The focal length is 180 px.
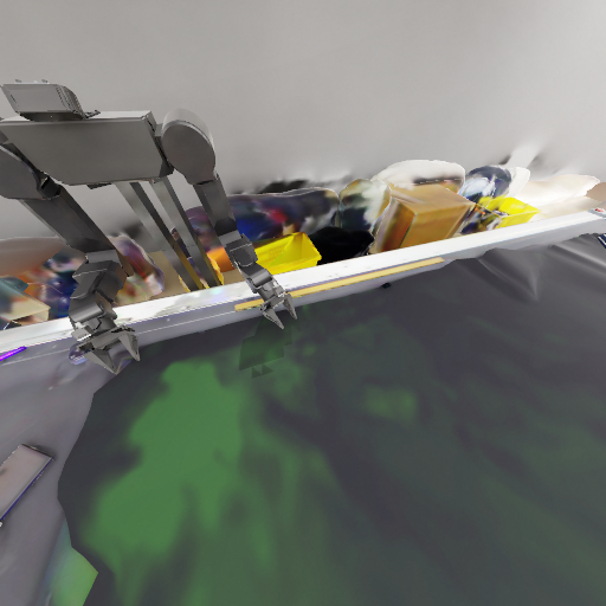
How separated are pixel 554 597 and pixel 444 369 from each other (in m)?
0.388

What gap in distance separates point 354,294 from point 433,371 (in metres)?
0.359

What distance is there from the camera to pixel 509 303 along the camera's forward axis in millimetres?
712

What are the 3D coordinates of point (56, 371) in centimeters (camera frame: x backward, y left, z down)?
(-54.8, 74.7, 20.6)

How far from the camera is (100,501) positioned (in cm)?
38.0

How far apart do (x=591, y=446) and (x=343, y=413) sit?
0.598 metres

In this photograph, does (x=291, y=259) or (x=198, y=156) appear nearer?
(x=198, y=156)

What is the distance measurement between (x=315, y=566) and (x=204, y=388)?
0.427m

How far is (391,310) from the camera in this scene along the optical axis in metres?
0.687

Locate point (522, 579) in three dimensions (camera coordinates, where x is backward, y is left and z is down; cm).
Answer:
(-32.5, -39.4, 49.6)

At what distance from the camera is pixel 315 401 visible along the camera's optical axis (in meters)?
0.496

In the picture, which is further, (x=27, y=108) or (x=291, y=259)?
(x=291, y=259)

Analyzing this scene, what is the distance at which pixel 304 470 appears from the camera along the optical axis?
1.349 ft

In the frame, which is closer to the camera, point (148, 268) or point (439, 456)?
point (439, 456)

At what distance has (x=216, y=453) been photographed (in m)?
0.428

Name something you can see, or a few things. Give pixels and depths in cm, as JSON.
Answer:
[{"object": "long yellow strip", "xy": [347, 282], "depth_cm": 77.6}]

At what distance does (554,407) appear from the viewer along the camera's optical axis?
0.492 metres

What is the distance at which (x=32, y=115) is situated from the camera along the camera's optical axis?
0.329 m
